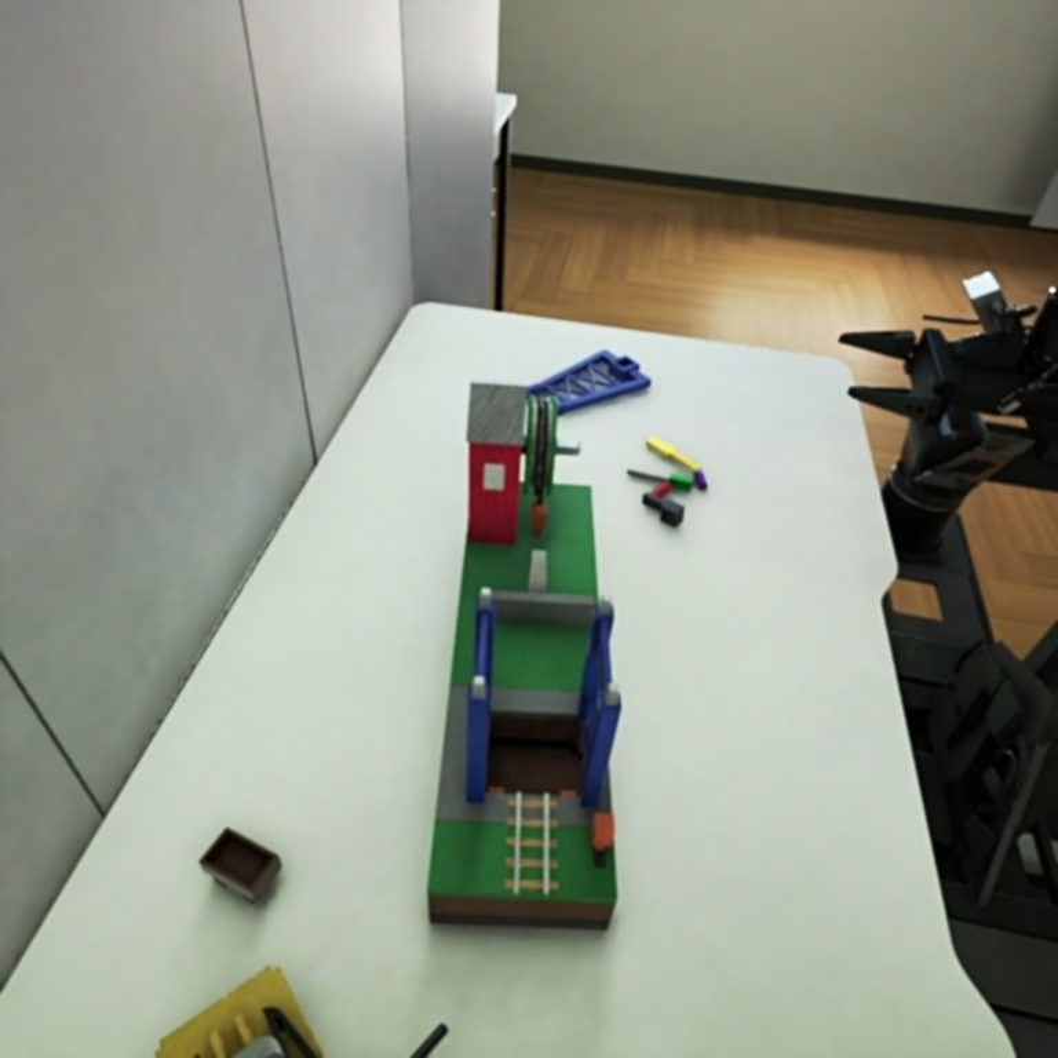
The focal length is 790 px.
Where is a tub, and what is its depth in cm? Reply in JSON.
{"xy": [233, 850], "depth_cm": 51.7}
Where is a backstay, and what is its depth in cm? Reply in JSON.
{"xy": [623, 369], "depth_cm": 97.6}
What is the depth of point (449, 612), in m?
0.70
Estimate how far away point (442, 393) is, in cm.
94.9
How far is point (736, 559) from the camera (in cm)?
76.9
